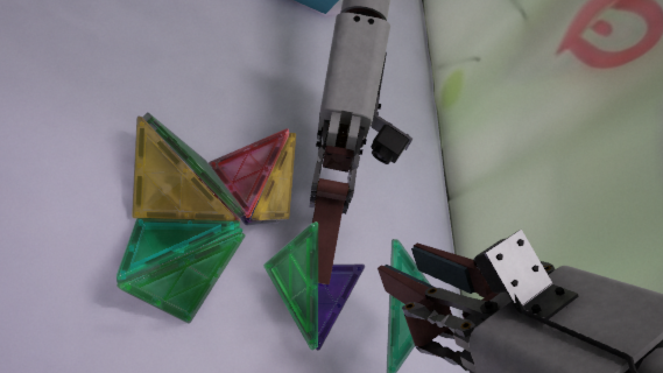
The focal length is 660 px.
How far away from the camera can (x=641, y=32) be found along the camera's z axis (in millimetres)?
600

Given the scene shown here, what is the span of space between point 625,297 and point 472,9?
0.517m

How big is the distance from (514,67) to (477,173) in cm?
11.8

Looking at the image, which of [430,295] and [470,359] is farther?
[430,295]

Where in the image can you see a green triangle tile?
(184, 281)

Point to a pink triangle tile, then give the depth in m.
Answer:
(248, 181), 0.503 m

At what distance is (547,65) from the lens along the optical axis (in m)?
0.665

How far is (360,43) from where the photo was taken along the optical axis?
0.499 m

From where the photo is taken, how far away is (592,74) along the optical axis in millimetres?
629

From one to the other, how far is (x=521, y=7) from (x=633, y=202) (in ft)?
0.850

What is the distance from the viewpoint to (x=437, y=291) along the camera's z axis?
1.333 feet

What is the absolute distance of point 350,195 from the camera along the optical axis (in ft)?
1.578

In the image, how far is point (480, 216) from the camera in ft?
2.195

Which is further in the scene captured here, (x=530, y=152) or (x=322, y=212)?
(x=530, y=152)

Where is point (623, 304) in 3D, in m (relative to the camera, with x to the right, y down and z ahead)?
(0.147, 0.059, 0.329)

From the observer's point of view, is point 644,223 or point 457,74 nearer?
point 644,223

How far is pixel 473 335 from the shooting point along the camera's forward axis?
35.2 centimetres

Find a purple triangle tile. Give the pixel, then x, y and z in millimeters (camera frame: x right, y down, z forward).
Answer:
(337, 287), at (5, 76, 493)

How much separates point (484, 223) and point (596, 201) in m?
0.125

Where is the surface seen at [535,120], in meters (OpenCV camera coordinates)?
(0.206, -0.067, 0.663)
